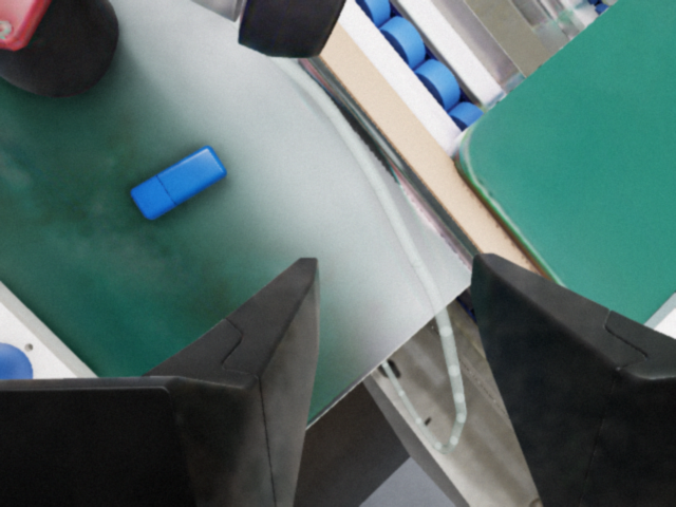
point column 174, row 104 offset from gripper (L/R) (inches) = left 5
tool tip to the pale air hose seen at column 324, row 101 along axis (inches) = 9
nearest fingertip candidate the blue rounded block seen at column 191, row 174 vs point column 340, row 469 = blue rounded block seen at column 191, row 174
